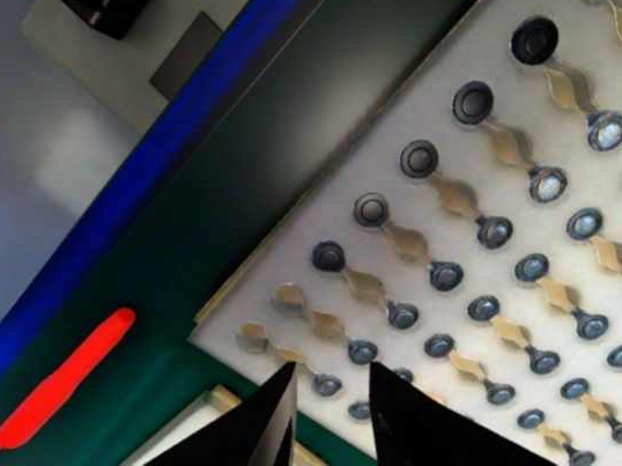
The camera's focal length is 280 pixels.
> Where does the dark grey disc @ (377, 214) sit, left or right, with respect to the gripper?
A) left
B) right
B) right
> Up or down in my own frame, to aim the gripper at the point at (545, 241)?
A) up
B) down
A) up
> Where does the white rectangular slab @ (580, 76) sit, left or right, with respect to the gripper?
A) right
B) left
A) right
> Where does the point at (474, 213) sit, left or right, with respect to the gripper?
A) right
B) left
A) right
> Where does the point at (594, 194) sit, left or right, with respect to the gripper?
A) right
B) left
A) right
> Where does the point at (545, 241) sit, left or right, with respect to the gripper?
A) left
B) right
B) right
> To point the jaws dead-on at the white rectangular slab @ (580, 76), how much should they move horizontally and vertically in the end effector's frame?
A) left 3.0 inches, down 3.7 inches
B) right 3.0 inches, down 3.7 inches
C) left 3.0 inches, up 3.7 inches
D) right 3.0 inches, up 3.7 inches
D) right 3.0 inches, up 3.7 inches
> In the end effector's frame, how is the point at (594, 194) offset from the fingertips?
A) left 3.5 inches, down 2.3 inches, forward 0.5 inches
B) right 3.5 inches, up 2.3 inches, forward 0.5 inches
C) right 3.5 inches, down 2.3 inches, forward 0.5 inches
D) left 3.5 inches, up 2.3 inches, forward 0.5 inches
B) right 3.5 inches, up 2.3 inches, forward 0.5 inches
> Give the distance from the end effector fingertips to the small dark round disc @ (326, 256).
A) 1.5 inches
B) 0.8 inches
A) 1.5 inches
